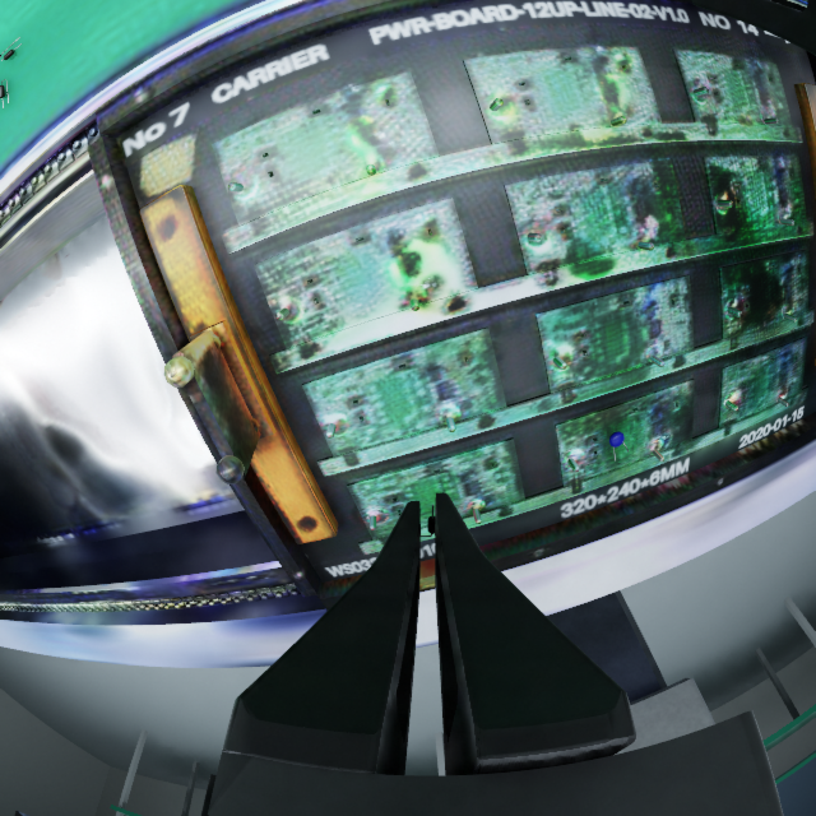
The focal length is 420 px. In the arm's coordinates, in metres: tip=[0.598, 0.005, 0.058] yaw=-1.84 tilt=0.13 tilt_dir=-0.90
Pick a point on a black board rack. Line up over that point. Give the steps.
Black board rack: pixel (231, 328)
Spot straight below the gripper: (418, 436)
Offset right in the image: about -0.061 m
Offset up in the image: about 0.045 m
Image right, in the arm's axes = (cos(yaw), sin(yaw)) = (cos(-1.84), sin(-1.84)) = (-0.266, -0.964)
Image up, in the arm's axes = (-sin(yaw), cos(yaw)) = (0.964, -0.266)
Move = offset right * image right + offset up * image up = -0.061 * (-0.266, -0.964) + 0.045 * (0.964, -0.266) = (0.060, 0.047) m
New position = tip + move = (0.598, 0.005) + (0.060, 0.047) = (0.658, 0.052) m
Distance to move = sqrt(0.060^2 + 0.047^2) = 0.076 m
Lined up before moving (within 0.02 m)? 0.076 >= 0.02, so no
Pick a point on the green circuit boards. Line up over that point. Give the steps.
Green circuit boards: pixel (756, 390)
Spot straight below the gripper: (418, 436)
Offset right in the image: about 0.164 m
Offset up in the image: about 0.013 m
Image right, in the arm's axes = (cos(yaw), sin(yaw)) = (cos(-1.84), sin(-1.84)) = (-0.266, -0.964)
Image up, in the arm's axes = (-sin(yaw), cos(yaw)) = (0.964, -0.266)
Move = offset right * image right + offset up * image up = 0.164 * (-0.266, -0.964) + 0.013 * (0.964, -0.266) = (-0.031, -0.162) m
New position = tip + move = (0.598, 0.005) + (-0.031, -0.162) = (0.567, -0.157) m
Distance to move = sqrt((-0.031)^2 + (-0.162)^2) = 0.165 m
Lined up before moving (within 0.02 m)? 0.165 >= 0.02, so no
